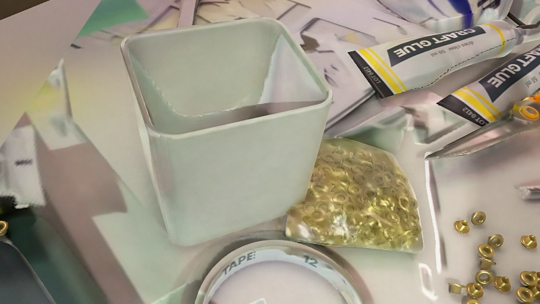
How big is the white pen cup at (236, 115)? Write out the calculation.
Physical size ~ 10.8 cm
Opposite edges: (215, 22), (261, 222)
Size in the image = sqrt((261 - 215)**2 + (222 - 22)**2) = 205 px
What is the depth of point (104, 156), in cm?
26.4
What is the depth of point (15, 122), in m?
0.278
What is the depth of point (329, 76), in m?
0.320
